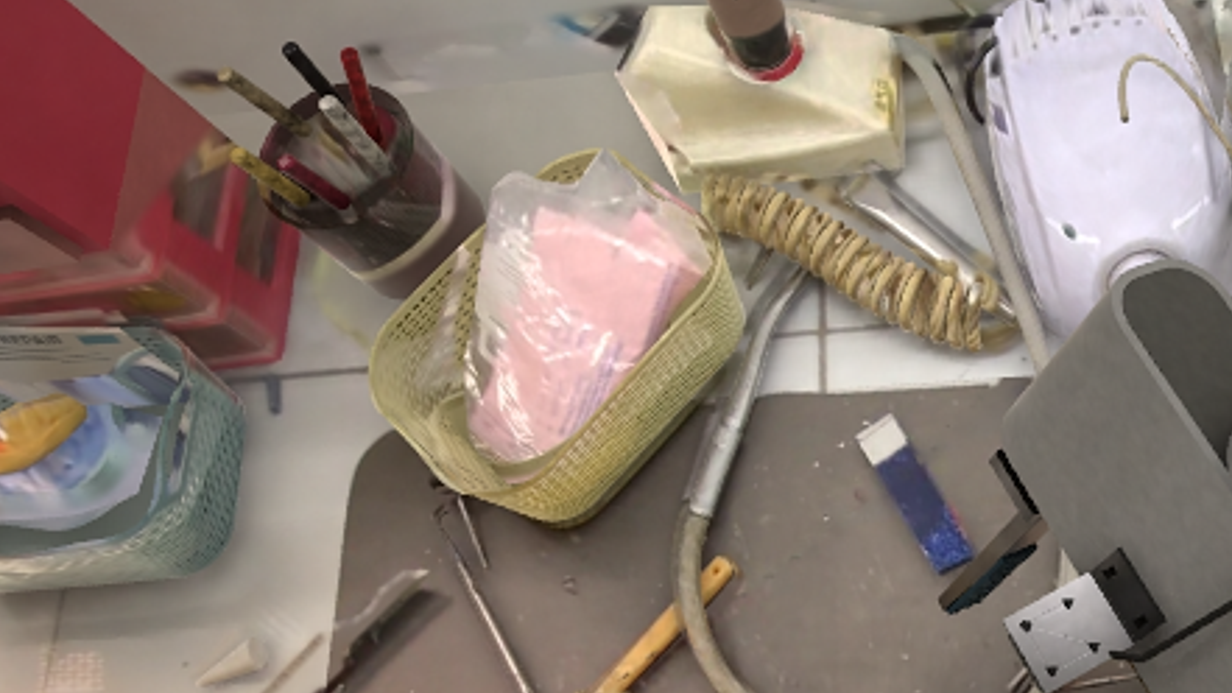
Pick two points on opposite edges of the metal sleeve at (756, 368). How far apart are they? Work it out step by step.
Physical span ≈ 13.2 cm
Edges: (694, 510), (801, 265)
Apparent span = √((801 - 694)² + (510 - 265)²) = 267 px
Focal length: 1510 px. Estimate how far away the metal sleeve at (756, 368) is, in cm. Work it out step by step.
Distance from the camera = focal length × physical span / apparent span = 1510 × 13.2 / 267 = 74.7 cm
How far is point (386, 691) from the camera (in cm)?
71.2
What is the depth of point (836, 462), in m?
0.717
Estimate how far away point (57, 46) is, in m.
0.627
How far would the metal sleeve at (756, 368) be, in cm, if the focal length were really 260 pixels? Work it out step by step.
Distance from the camera = focal length × physical span / apparent span = 260 × 13.2 / 267 = 12.9 cm
